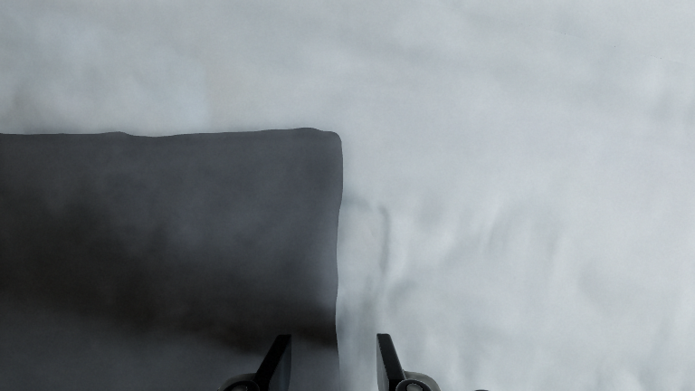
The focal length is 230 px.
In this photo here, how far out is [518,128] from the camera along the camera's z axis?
0.13 m

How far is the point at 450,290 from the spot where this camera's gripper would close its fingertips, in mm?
70

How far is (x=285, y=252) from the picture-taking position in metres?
0.12

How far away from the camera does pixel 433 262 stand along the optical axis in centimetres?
13.2

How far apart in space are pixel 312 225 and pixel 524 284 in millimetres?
124

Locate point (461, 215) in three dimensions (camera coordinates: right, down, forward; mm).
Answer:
(66, 12, 133)

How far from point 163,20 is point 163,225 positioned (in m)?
0.12

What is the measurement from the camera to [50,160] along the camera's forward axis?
0.409ft

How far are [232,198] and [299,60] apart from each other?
0.284ft

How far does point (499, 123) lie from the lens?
13.0 centimetres

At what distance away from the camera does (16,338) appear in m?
0.12

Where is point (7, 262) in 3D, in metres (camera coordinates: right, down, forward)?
(-0.182, 0.036, 0.123)

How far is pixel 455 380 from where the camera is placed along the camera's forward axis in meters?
0.13

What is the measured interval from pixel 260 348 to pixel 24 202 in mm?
148

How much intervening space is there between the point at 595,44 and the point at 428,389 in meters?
0.20

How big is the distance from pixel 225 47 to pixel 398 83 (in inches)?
3.95

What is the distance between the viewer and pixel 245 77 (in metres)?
0.13

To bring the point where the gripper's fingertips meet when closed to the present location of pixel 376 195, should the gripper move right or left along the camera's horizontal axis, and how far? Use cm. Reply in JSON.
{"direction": "right", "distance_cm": 2.3}

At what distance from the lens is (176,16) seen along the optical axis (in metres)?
0.13

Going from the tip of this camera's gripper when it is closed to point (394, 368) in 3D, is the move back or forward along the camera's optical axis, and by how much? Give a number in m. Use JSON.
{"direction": "back", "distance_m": 0.030}

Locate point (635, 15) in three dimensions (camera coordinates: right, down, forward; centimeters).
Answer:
(16.6, -10.4, 13.3)

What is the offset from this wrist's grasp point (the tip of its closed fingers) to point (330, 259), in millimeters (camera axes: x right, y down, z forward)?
(-3, -44, 10)
